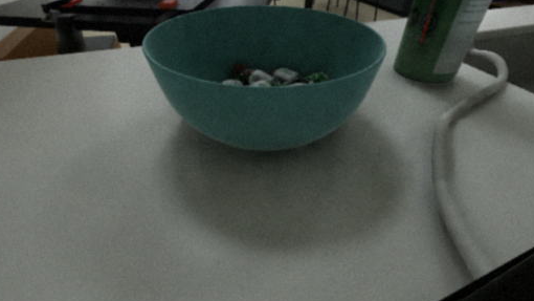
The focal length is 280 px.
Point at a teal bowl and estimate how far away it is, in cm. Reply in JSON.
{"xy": [221, 38], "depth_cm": 26.8}
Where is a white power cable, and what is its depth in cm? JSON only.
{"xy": [441, 193], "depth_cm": 16.0}
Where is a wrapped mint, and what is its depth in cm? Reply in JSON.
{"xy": [248, 76], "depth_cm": 26.2}
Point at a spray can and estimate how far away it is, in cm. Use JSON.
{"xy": [428, 30], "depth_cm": 26.5}
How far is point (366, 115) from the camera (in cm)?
24.5
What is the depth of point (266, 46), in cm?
28.2
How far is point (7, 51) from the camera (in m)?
1.392
